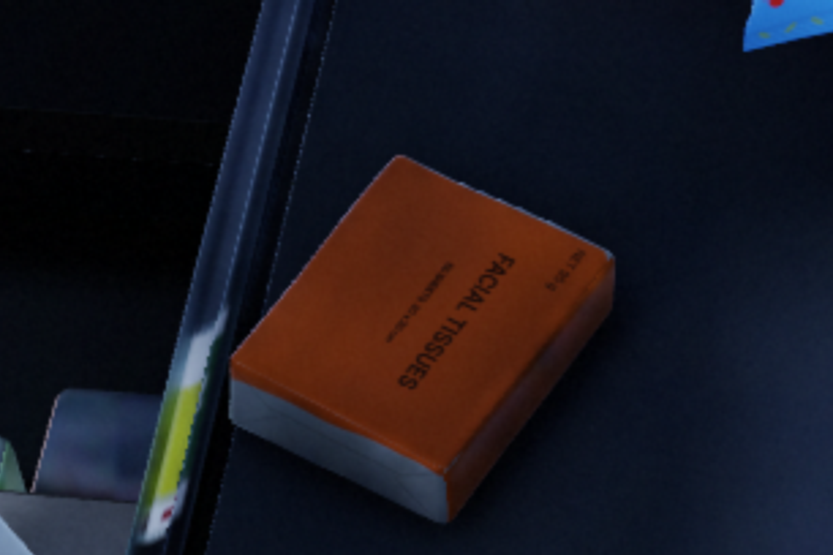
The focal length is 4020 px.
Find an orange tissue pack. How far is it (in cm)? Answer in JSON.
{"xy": [510, 300], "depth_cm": 136.6}
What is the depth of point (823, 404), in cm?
137.9
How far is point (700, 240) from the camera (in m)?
1.421
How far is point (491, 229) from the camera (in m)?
1.383
